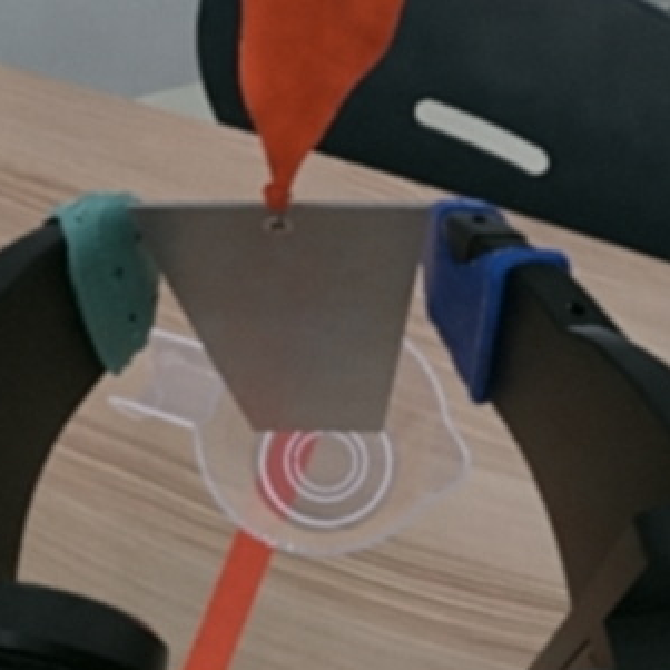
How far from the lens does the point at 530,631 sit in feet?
0.99

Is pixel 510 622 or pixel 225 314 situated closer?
pixel 225 314

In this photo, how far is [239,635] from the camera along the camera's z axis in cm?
30.4

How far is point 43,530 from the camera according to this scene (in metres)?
0.32

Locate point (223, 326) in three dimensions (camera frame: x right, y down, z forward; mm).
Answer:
(-22, -2, 136)

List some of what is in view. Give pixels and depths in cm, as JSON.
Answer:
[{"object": "orange tape", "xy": [234, 597], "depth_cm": 31.0}, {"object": "grey metal plate", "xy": [352, 270], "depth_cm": 11.1}]

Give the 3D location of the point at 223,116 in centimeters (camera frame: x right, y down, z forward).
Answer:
(-8.9, -17.0, 51.9)

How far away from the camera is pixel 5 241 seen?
1.222 ft

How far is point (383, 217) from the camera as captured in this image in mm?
95

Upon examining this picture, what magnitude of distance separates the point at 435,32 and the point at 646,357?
0.42 meters

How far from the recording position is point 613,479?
0.258 ft

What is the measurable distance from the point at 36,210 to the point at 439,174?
0.29 meters

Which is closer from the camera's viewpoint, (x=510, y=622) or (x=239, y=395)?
(x=239, y=395)

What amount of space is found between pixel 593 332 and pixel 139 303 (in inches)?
2.82

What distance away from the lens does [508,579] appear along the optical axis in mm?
311

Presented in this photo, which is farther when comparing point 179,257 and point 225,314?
point 225,314

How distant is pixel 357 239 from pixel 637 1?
0.37 m

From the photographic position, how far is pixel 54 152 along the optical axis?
393 millimetres
